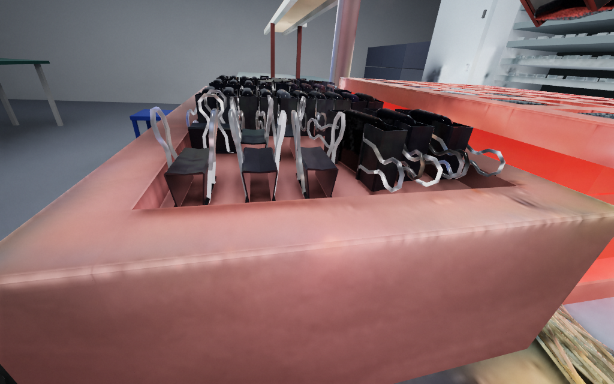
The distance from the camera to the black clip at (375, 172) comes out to 0.12 m.
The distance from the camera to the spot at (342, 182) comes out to 0.14 m.
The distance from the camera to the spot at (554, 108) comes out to 0.19 m.
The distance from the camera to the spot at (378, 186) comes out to 0.13 m.
